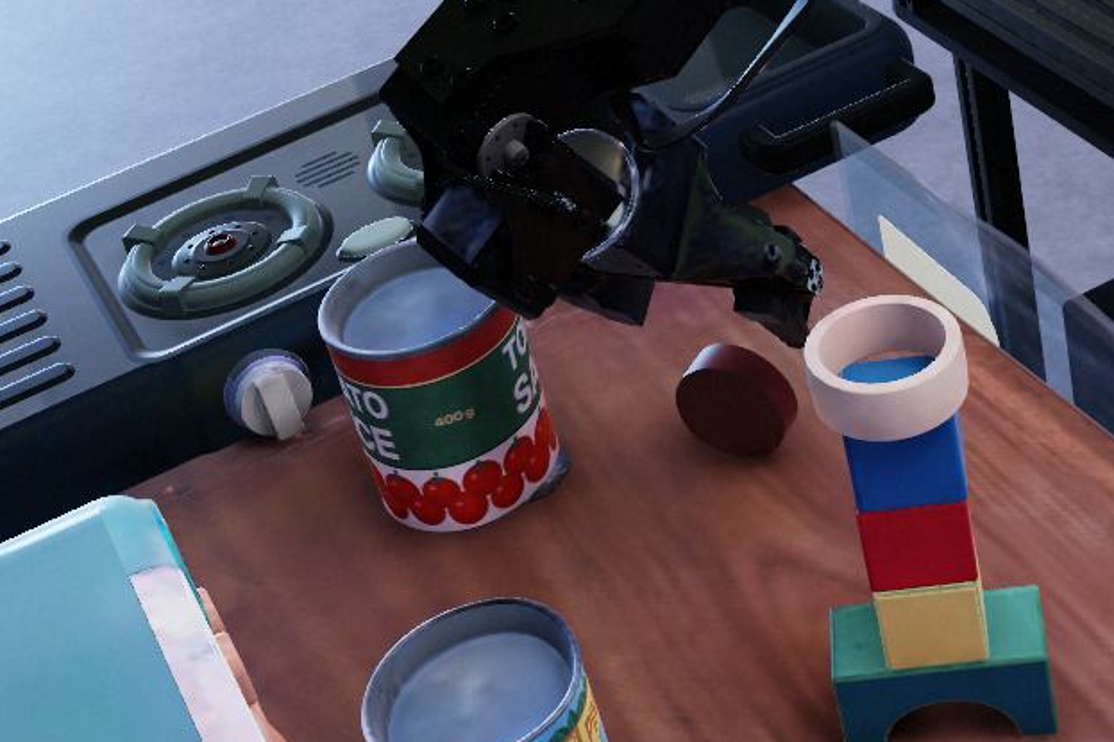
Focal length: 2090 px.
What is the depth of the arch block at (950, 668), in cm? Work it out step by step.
True span ≈ 6.1 cm
Edge pixels: (831, 682), (1049, 658)
Span in pixels = √((1049 − 831)² + (682 − 658)²) = 219 px
Depth = focal length × true span ÷ span in pixels = 2090 × 6.1 ÷ 219 = 58.2 cm
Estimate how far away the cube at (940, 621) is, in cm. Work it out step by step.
True span ≈ 3.0 cm
Edge pixels: (880, 633), (985, 613)
Span in pixels = √((985 − 880)² + (633 − 613)²) = 107 px
Depth = focal length × true span ÷ span in pixels = 2090 × 3.0 ÷ 107 = 58.6 cm
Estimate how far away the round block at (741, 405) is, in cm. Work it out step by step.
True span ≈ 4.0 cm
Edge pixels: (688, 370), (786, 435)
Span in pixels = √((786 − 688)² + (435 − 370)²) = 118 px
Depth = focal length × true span ÷ span in pixels = 2090 × 4.0 ÷ 118 = 70.8 cm
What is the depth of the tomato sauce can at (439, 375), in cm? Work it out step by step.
True span ≈ 10.4 cm
Edge pixels: (391, 245), (493, 521)
Span in pixels = √((493 − 391)² + (521 − 245)²) = 294 px
Depth = focal length × true span ÷ span in pixels = 2090 × 10.4 ÷ 294 = 73.9 cm
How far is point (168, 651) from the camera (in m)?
0.473
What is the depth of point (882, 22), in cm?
88.8
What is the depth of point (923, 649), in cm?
58.3
